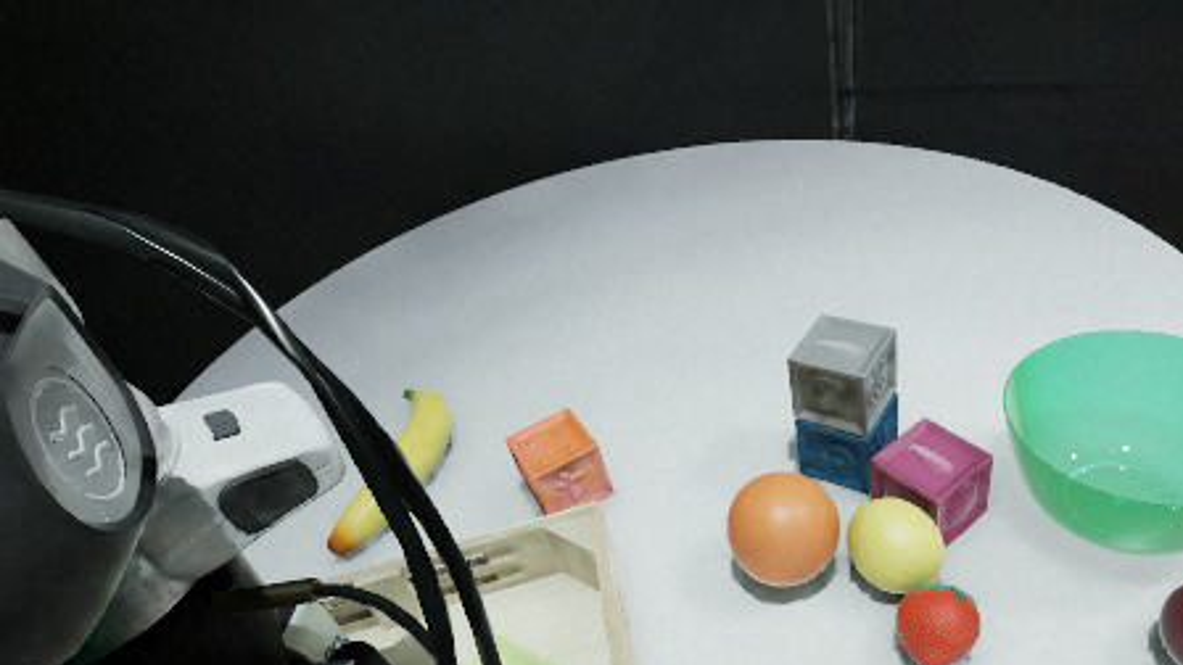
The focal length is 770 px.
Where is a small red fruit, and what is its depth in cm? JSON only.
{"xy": [938, 637], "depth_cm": 40.9}
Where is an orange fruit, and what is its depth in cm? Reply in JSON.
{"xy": [782, 515], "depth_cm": 45.2}
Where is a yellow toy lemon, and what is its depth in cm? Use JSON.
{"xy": [893, 539], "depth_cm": 44.7}
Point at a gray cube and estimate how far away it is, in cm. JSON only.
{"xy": [825, 383], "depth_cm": 50.0}
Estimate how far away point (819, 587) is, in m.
0.49
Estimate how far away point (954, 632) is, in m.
0.41
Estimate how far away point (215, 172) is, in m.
1.12
